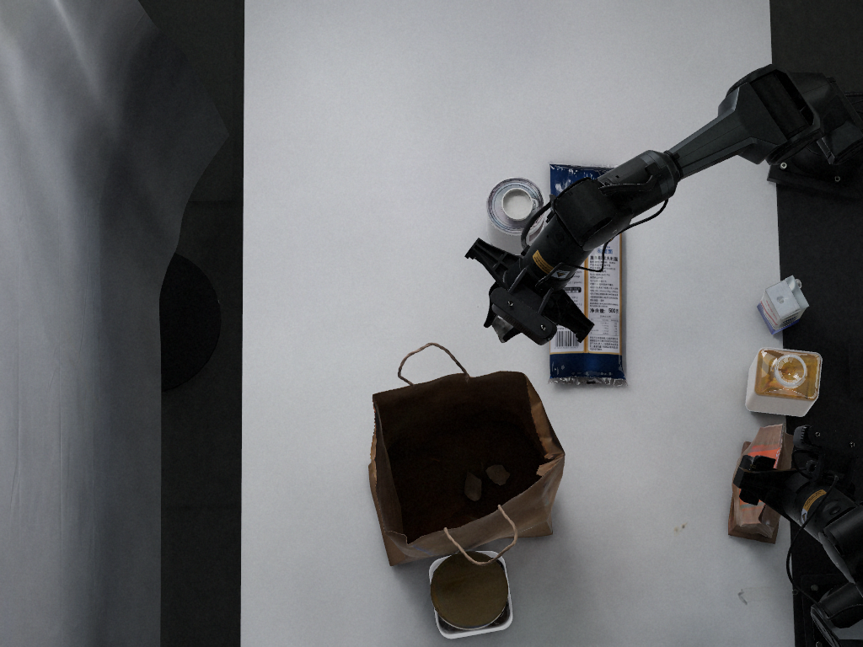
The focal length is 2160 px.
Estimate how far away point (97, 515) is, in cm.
283.7
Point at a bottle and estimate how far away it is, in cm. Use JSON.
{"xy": [787, 370], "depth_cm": 260.9}
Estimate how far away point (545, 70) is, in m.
2.832
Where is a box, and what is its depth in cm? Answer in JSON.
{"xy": [774, 307], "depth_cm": 265.7}
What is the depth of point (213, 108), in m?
3.370
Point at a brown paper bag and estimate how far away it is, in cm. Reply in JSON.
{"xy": [422, 517], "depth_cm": 271.3}
